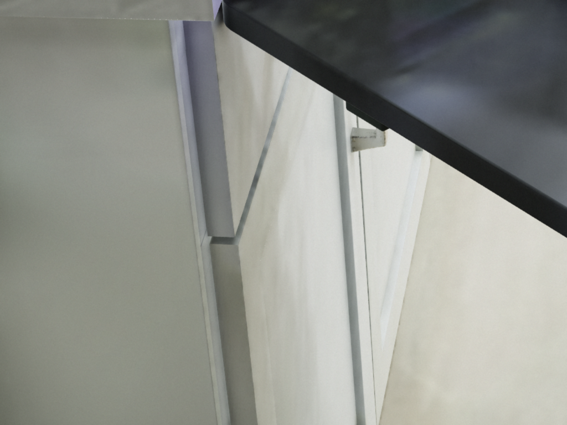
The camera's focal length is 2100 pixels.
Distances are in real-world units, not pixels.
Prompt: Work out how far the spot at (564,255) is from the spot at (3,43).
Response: roughly 4.4 feet

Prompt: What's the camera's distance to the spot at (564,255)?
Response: roughly 8.1 feet

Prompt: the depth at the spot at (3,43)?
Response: roughly 4.1 feet

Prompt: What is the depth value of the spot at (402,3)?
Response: roughly 4.1 feet

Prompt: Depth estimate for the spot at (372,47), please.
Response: roughly 4.0 feet

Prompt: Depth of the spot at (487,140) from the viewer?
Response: roughly 3.7 feet

